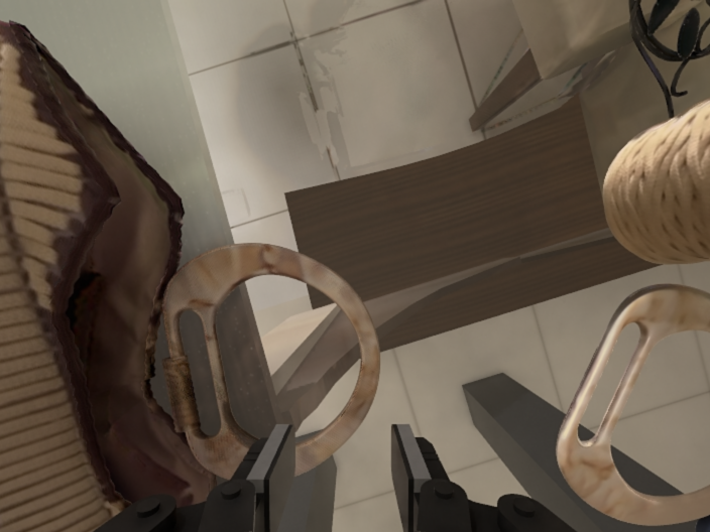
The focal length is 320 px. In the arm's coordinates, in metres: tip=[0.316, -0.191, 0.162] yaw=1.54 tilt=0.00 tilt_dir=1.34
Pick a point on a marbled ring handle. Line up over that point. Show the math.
Marbled ring handle: pixel (634, 507)
Where the gripper would land: (347, 373)
Error right in the picture: about 0.196 m
Error up in the picture: about -0.090 m
Picture right, in the arm's axes = (cos(yaw), sin(yaw)) = (cos(1.54), sin(1.54)) = (0.031, 1.000)
Picture up, in the arm's axes = (-sin(yaw), cos(yaw)) = (-1.000, 0.031)
Move = error right * picture right + error up * picture up = 0.196 * (0.031, 1.000) + (-0.090) * (-1.000, 0.031) = (0.096, 0.193) m
New position = tip + move = (0.316, -0.191) + (0.096, 0.193) = (0.412, 0.002) m
Length of the move = sqrt(0.096^2 + 0.193^2) = 0.216 m
Already lined up (within 0.02 m)? 0.216 >= 0.02, so no
